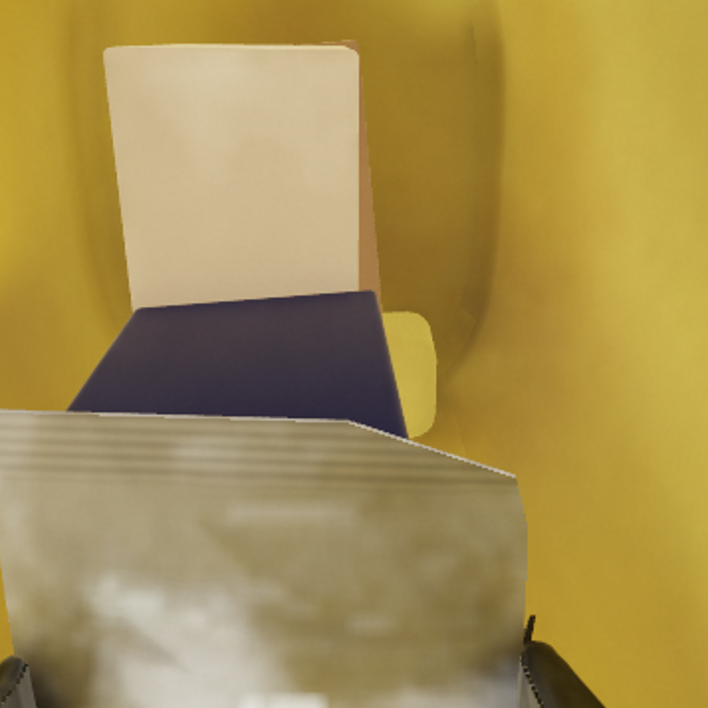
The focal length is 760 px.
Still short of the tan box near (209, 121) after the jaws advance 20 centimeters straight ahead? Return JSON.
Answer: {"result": false}
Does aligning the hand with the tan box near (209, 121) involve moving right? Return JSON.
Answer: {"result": false}
